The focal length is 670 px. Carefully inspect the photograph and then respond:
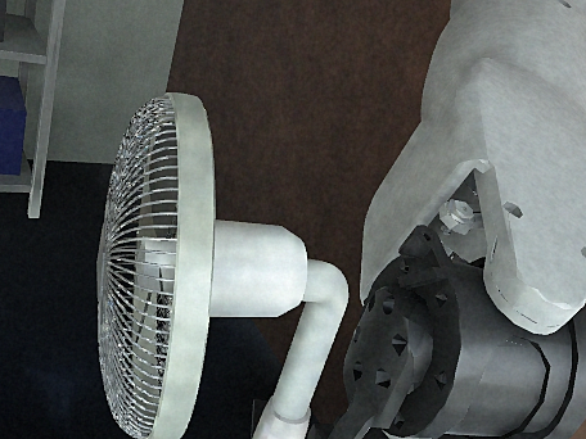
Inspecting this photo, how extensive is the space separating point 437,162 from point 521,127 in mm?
38

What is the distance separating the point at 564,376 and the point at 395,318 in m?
0.06

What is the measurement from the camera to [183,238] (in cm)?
43.6

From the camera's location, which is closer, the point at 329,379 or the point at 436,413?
the point at 436,413

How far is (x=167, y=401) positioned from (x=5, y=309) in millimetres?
1453

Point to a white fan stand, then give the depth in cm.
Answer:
(275, 438), 71.8 cm

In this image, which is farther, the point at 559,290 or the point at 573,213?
the point at 573,213

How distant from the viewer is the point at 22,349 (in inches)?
64.51

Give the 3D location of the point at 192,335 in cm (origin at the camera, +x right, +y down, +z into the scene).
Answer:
(-6.6, 7.6, 43.9)

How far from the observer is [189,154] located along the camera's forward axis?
1.512 feet

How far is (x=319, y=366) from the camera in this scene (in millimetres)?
689

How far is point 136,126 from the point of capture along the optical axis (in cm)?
51.6

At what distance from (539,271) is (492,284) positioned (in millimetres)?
14

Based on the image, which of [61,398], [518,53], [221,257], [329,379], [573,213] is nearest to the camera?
[573,213]

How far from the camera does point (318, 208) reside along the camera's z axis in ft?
5.61

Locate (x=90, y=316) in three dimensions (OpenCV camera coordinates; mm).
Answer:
(-545, 261, 1819)

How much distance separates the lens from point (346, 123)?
1610mm

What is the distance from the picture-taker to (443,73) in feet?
1.22
